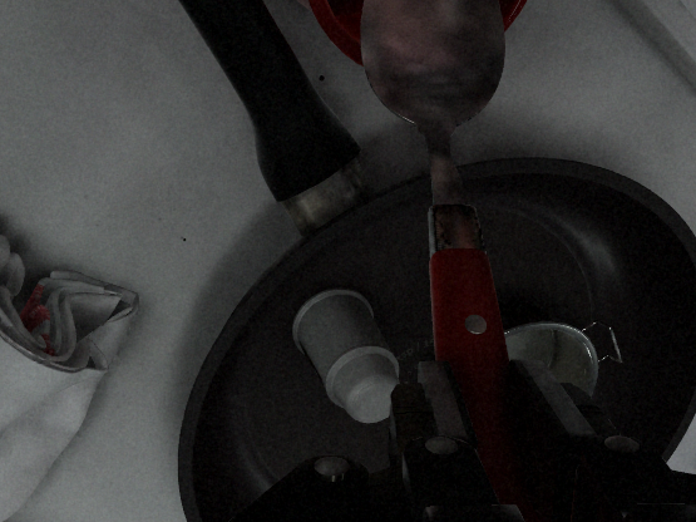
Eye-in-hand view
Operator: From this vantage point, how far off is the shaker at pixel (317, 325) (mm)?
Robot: ~392 mm
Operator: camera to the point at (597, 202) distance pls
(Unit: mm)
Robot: ~417 mm
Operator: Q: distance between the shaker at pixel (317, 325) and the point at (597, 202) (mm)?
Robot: ~164 mm
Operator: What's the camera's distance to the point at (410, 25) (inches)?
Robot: ~8.8 in
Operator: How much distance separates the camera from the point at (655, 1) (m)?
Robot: ~0.364 m
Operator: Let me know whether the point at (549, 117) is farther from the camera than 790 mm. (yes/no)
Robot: No
